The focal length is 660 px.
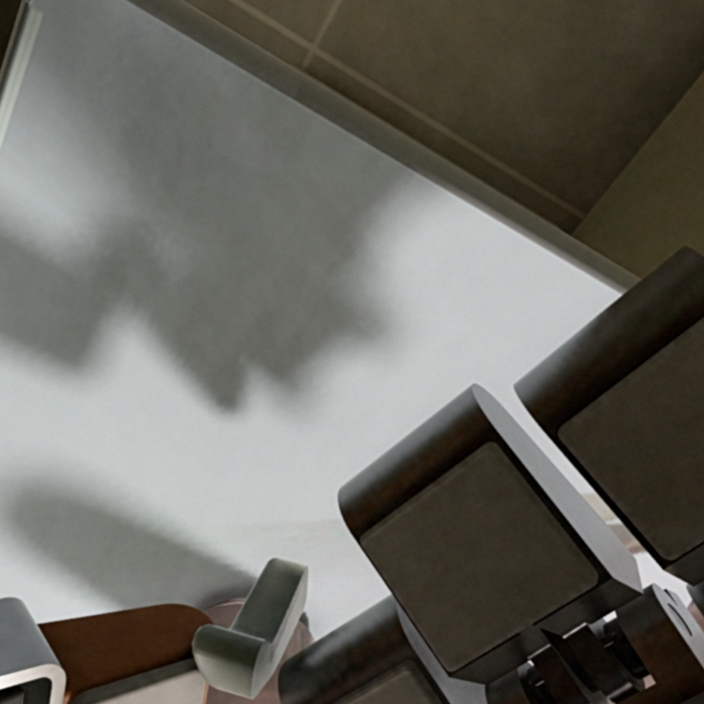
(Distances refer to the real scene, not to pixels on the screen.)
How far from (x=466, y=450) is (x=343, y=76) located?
831mm

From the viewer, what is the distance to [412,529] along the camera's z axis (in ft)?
0.320

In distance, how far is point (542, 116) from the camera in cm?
87.9

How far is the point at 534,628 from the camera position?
0.100 metres

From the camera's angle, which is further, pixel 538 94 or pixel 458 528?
pixel 538 94

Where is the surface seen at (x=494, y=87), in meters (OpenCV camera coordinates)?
(0.184, -0.343, 0.857)

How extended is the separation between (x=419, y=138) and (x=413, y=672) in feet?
2.801

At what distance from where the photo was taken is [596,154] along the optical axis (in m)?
0.909

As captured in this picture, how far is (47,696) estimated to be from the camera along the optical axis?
0.099 metres

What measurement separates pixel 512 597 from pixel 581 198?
934 millimetres

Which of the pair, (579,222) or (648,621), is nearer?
(648,621)

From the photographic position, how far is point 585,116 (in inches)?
34.71

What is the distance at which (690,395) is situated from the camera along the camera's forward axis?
0.260 feet

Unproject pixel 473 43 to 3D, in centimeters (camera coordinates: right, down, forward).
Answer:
(15.2, -38.8, 82.8)

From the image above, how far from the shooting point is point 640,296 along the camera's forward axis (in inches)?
3.38

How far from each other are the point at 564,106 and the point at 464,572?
895 mm

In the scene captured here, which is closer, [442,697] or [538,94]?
[442,697]
